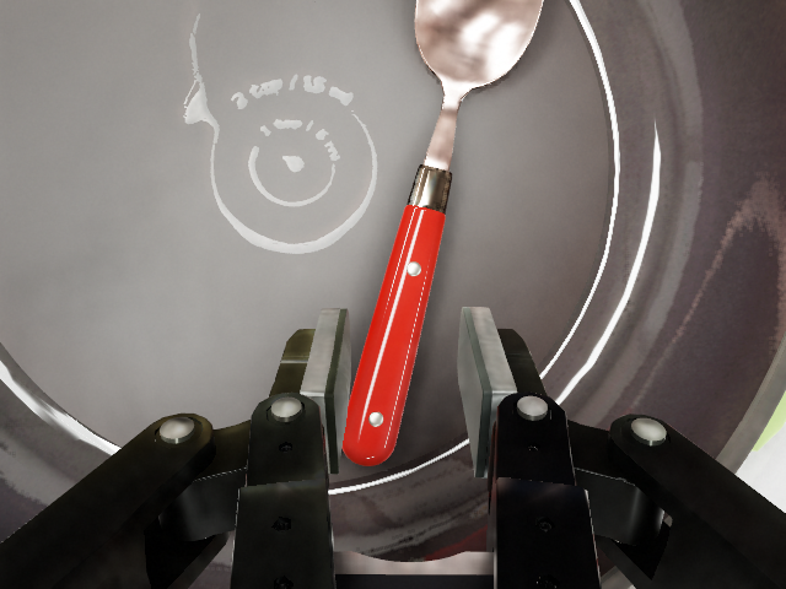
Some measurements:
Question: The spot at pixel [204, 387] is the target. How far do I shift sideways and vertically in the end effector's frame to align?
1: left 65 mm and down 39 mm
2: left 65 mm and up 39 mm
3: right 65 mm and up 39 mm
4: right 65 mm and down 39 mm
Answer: 1

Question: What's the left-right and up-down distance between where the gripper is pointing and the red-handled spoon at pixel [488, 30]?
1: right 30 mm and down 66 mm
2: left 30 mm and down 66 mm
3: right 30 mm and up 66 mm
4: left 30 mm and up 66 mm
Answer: 3

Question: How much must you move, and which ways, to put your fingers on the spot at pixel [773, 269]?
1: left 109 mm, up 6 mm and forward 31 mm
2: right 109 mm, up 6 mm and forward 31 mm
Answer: 2

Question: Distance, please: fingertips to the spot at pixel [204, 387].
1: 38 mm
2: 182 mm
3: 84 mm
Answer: 3

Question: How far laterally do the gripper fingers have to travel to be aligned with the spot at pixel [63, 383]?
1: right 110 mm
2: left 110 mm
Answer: 2

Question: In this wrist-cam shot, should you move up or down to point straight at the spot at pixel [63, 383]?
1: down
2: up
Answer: 1

